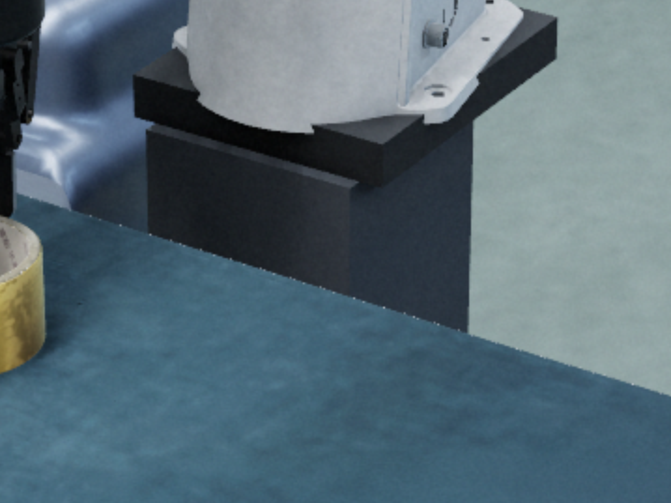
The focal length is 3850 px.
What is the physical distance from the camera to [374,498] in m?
1.88

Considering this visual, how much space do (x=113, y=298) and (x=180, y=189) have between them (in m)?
0.20

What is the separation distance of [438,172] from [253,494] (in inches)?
16.96

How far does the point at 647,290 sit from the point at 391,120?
1459 millimetres

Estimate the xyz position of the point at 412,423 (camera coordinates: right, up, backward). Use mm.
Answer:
(39, -87, -1948)

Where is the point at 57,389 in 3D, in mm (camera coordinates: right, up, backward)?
(-143, -71, -1975)

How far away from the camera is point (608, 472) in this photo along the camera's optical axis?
1.91 meters

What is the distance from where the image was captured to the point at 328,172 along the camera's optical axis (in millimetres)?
2198

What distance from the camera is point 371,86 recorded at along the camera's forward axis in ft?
7.19

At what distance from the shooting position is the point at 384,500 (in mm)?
1883

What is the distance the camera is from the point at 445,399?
196.9 cm

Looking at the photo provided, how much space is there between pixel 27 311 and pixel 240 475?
162 mm

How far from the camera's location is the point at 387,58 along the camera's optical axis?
218.8 cm

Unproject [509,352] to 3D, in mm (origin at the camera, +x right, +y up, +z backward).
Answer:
(91, -53, -2012)

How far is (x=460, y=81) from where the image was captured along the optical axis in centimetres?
223.4

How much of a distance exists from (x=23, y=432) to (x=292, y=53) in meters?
0.34

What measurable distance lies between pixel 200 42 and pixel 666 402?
1.351ft

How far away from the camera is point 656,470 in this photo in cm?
190.9
